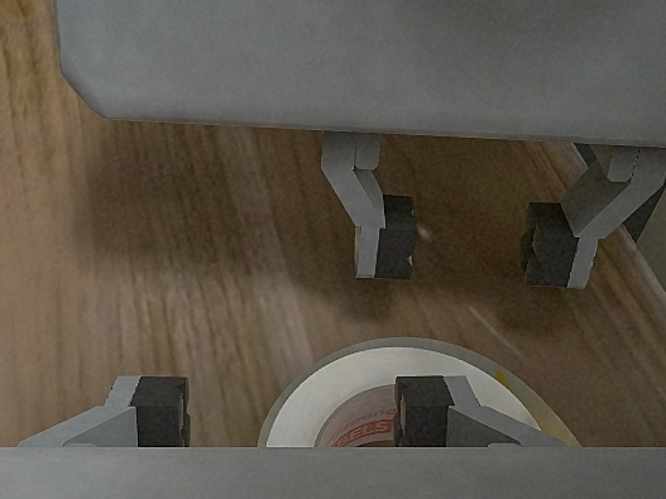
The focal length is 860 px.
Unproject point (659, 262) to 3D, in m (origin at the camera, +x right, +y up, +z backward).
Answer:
(0.524, -0.021, -1.421)

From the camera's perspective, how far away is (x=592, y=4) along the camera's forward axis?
0.180 m

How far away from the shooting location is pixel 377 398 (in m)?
0.206

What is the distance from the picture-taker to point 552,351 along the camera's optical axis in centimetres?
24.6

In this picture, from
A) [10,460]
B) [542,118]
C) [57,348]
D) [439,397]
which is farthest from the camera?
[57,348]

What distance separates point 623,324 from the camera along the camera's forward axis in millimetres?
254

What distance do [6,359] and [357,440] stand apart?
0.098 meters

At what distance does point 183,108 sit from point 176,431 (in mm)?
72

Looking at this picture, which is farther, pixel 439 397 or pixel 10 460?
pixel 439 397

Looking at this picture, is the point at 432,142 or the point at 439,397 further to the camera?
the point at 432,142

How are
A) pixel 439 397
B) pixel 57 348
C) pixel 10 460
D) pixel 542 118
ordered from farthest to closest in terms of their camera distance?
1. pixel 57 348
2. pixel 542 118
3. pixel 439 397
4. pixel 10 460

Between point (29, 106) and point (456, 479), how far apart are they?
0.227 meters

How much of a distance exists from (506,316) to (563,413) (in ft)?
0.108

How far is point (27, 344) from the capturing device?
0.772 ft

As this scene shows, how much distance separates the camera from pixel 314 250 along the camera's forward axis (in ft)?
0.863

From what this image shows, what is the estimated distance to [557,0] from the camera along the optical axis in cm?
18.0

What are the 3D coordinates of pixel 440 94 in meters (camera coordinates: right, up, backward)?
(0.023, 0.034, -0.190)

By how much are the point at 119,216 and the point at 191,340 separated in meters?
0.052

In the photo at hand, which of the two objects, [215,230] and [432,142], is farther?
[432,142]

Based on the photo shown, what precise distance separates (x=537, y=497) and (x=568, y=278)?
0.116 metres

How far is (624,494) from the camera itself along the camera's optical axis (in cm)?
12.1

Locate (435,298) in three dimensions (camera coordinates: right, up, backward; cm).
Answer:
(3.0, -1.4, -25.5)

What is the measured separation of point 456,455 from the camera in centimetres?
13.0
